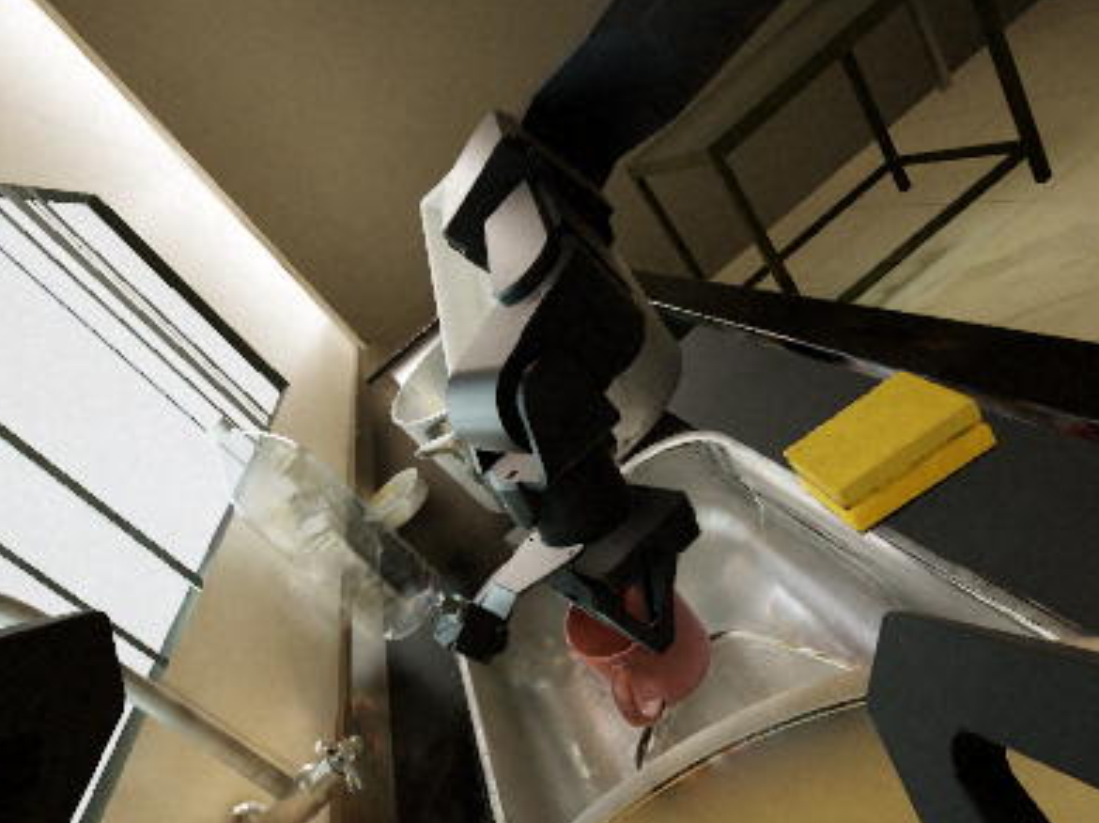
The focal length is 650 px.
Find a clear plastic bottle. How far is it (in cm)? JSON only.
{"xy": [379, 596], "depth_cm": 73.8}
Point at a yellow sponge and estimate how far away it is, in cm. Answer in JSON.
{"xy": [838, 466], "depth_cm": 46.9}
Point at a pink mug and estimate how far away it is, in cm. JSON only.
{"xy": [618, 658], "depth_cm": 39.0}
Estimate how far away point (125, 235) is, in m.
1.234
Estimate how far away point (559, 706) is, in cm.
69.4
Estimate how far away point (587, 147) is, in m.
0.525
